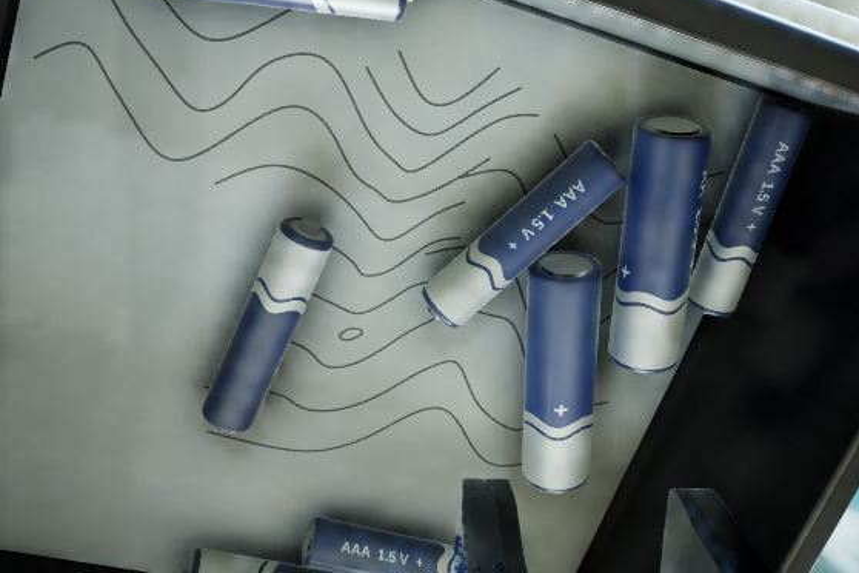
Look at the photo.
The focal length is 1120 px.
the large battery @ (571,402) longest dimension (millimeters) = 50
the small battery @ (727,282) longest dimension (millimeters) = 44
the small battery @ (727,282) real width (millimeters) = 10
object width the large battery @ (571,402) (millimeters) = 14
distance from the large battery @ (571,402) to the small battery @ (727,282) (millimeters) = 38
